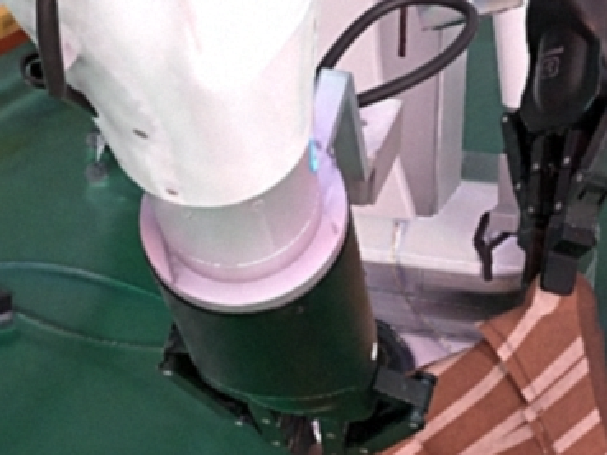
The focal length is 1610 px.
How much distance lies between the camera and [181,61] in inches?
15.65

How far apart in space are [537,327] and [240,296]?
441mm

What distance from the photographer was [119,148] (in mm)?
469

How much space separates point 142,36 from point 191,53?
1.7 cm

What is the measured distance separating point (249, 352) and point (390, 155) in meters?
0.137

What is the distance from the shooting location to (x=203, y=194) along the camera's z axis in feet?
1.554

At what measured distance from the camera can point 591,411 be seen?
0.961m

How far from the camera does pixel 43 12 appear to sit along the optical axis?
0.360m

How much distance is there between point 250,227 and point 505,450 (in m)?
0.492

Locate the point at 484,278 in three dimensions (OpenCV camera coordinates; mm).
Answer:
(301, 86, 2716)

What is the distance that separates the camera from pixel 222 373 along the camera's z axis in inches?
23.13

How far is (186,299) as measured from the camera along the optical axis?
0.539 meters

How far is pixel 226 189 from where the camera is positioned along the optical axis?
0.472m

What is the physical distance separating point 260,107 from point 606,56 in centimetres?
53.5

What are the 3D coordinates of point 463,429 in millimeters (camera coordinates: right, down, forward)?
(95, 121, 963)

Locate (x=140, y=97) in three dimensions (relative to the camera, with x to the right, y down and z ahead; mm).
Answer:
(-42, -33, 415)

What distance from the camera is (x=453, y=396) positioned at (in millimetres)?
959
